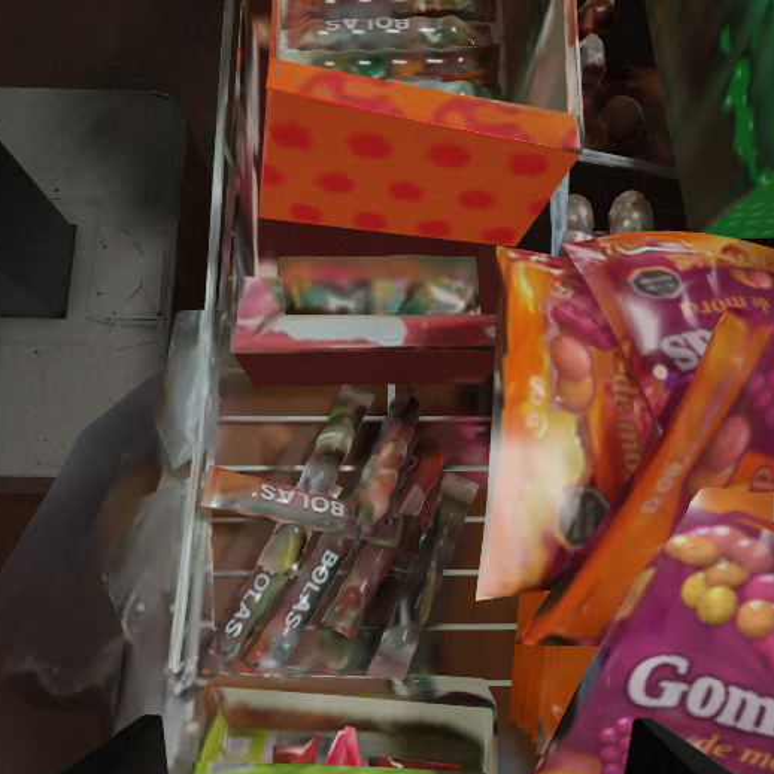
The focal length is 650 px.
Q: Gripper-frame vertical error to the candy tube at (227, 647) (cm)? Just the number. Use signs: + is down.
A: 10.7
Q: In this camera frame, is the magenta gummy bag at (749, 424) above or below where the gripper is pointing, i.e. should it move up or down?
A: up
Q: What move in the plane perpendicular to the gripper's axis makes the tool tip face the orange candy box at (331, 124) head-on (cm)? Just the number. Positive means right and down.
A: [-2.3, -11.3]
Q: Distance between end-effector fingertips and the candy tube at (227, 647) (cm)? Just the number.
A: 21.3
